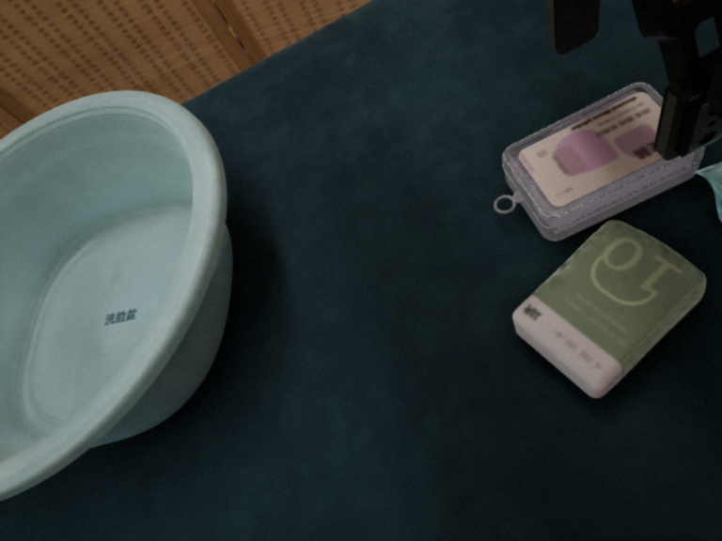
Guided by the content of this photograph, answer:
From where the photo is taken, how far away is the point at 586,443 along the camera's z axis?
23.6 cm

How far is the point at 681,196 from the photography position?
273mm

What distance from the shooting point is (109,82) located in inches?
41.54

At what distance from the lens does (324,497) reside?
26.6 centimetres

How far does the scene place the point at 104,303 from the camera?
376 millimetres

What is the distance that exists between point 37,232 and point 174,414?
0.196m

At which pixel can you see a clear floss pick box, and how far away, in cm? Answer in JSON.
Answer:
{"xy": [547, 165], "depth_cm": 27.9}

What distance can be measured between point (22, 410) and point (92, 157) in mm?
183

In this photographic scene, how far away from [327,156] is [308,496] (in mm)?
224

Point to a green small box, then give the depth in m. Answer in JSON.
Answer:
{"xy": [597, 314], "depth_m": 0.236}

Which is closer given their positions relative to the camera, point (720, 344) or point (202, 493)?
point (720, 344)

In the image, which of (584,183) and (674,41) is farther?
(584,183)

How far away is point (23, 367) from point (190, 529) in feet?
0.627

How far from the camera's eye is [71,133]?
0.366 m

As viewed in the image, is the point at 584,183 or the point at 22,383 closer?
the point at 584,183

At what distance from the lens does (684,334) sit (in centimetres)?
24.3

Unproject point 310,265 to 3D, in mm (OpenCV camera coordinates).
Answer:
(-32, -3, 335)

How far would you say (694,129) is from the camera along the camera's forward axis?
0.192 metres

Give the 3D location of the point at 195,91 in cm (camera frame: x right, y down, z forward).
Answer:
(-34.8, -37.6, 109.8)
